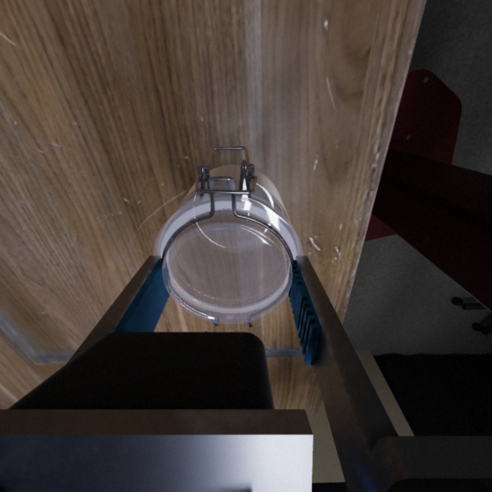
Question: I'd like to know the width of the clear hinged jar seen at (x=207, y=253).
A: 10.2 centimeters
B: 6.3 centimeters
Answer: B

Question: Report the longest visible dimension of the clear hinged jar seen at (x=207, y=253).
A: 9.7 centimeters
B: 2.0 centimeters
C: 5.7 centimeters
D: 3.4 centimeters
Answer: A

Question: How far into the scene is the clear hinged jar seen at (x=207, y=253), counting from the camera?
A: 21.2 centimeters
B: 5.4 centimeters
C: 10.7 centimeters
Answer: C

